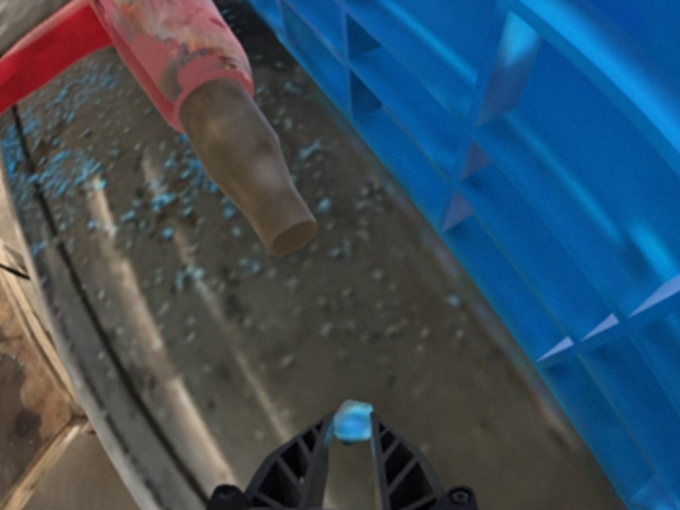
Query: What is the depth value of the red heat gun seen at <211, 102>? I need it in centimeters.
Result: About 17.8 cm.
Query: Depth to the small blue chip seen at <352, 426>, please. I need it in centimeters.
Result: 15.8 cm or so.
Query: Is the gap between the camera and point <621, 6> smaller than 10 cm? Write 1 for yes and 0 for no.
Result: 1
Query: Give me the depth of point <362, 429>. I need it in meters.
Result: I'd say 0.158 m.
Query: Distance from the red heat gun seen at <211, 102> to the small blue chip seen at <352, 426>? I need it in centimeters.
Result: They're about 14.4 cm apart.
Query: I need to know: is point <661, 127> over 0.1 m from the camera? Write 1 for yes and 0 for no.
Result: 0
